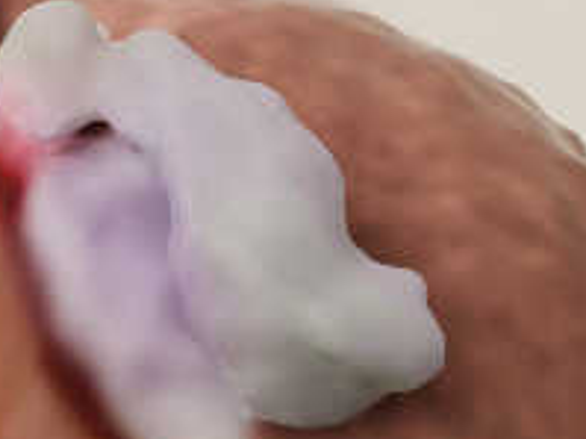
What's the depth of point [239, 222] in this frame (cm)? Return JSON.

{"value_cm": 11.4}

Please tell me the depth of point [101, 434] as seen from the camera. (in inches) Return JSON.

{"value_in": 4.8}

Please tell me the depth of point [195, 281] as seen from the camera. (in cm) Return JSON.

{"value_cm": 11.7}

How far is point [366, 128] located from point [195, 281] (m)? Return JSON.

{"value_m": 0.016}

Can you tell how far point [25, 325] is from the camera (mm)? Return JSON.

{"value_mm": 125}

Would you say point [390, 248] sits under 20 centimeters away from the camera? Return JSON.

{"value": true}

